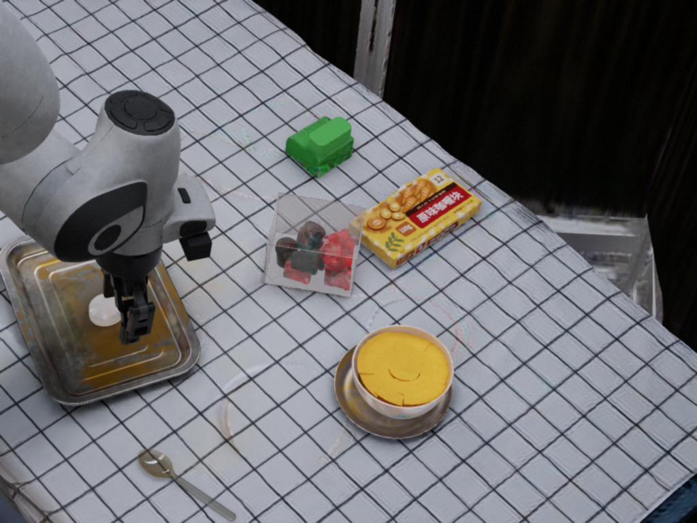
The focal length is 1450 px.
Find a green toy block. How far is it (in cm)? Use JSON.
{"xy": [304, 147], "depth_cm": 189.0}
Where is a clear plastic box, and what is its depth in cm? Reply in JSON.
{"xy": [321, 231], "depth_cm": 174.9}
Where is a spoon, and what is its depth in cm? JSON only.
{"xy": [150, 460], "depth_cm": 162.0}
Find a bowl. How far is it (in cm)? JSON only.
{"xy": [375, 404], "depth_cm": 163.7}
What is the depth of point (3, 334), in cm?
171.0
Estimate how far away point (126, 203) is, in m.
1.40
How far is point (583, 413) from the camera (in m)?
1.71
